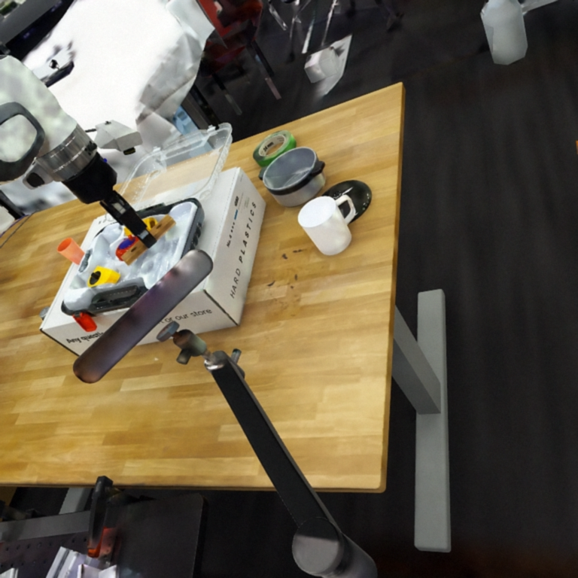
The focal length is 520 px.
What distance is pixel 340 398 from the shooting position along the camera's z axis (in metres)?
0.752

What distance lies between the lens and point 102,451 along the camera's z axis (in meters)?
0.921

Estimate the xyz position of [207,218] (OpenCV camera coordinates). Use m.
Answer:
(-0.159, -0.137, 1.007)

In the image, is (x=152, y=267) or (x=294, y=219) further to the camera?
(x=294, y=219)

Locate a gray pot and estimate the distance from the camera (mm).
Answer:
(284, 179), 1142 mm

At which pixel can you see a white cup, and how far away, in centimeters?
[334,231], 89.9 centimeters

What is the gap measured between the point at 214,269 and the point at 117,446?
0.358 metres

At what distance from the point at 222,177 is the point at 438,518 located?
0.940 m

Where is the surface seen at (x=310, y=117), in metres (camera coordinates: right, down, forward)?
(0.053, -0.427, 1.280)

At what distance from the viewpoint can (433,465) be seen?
1318 mm

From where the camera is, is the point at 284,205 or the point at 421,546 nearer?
the point at 284,205

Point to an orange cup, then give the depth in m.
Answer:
[67,249], 1.106 m

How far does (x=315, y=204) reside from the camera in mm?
917

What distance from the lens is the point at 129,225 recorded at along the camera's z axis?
84.0cm

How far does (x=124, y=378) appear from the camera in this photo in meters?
1.013

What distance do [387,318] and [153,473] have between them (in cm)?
45.1

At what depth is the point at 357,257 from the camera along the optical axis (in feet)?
2.982

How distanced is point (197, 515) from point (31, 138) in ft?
1.889

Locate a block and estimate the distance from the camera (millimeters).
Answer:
(157, 230), 922 millimeters

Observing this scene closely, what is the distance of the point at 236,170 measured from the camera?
1.066m

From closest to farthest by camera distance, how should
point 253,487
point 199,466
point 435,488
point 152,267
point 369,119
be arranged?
point 253,487, point 199,466, point 152,267, point 369,119, point 435,488
